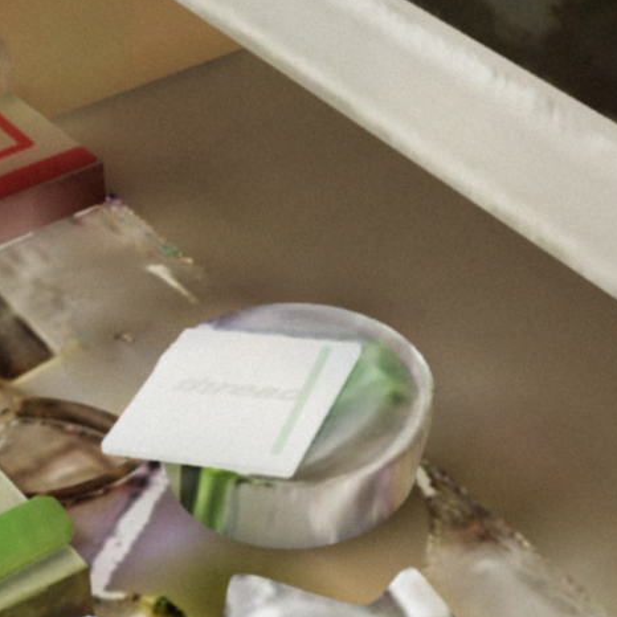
The point at (596, 380) appears at a camera distance of 54 cm.
The depth at the white card at (221, 397) is 49 cm.
Straight-line distance, the white card at (221, 397) to the point at (253, 148): 17 cm.
In camera coordinates, the point at (615, 366) has a depth of 55 cm.
In the comparison between the point at (184, 103) and the point at (352, 389), the closer to the camera is the point at (352, 389).
The Euclidean distance from the point at (184, 103) to the point at (596, 380) measures 21 cm.
The distance from the camera to the point at (253, 148) is 65 cm.
